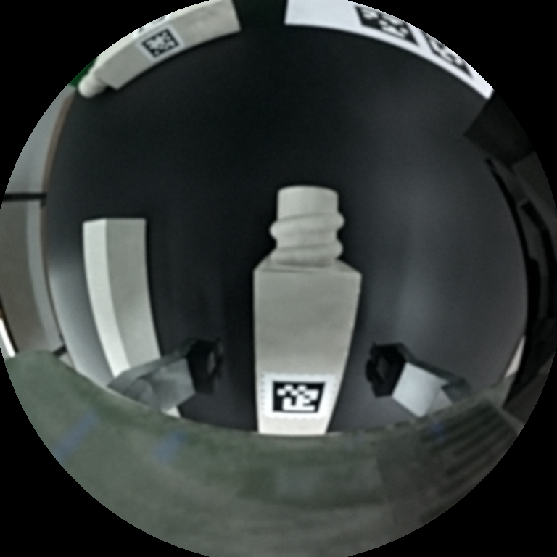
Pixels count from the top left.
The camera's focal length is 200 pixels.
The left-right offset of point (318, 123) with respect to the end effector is 10 mm right.
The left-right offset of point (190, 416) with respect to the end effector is 79 mm left.
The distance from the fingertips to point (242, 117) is 114 mm.
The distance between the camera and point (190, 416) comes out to 120 mm.
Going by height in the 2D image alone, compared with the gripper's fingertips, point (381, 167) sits higher.
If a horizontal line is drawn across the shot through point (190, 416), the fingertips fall above it.
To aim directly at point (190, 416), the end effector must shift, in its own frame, down.
